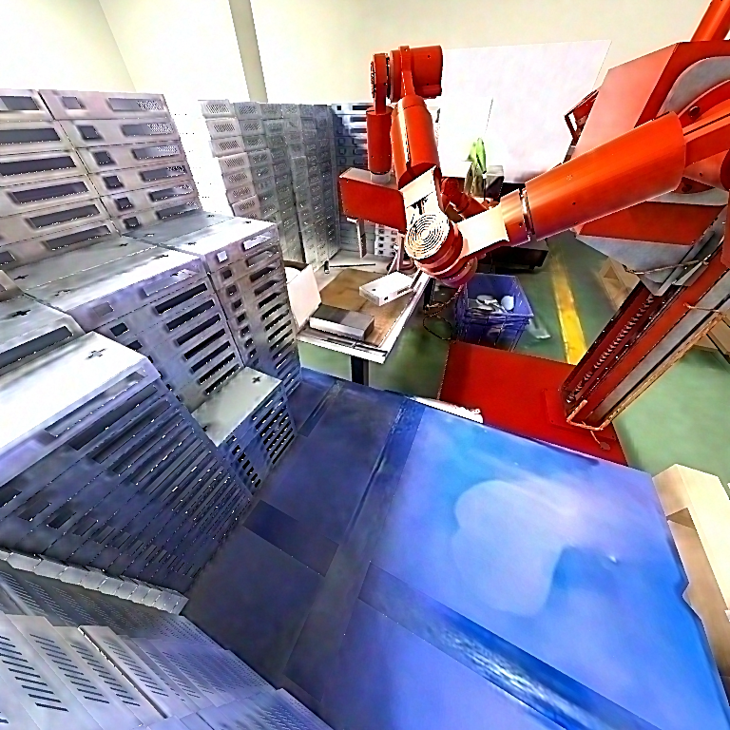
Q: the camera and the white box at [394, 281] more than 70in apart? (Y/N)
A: N
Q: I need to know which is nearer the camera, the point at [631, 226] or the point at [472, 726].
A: the point at [472, 726]
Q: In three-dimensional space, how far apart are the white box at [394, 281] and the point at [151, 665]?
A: 33.8in
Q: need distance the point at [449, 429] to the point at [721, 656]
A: 35.6in
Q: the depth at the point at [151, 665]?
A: 7.9in
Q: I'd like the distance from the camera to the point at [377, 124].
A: 16.6in
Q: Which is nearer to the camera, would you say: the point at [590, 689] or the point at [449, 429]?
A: the point at [590, 689]
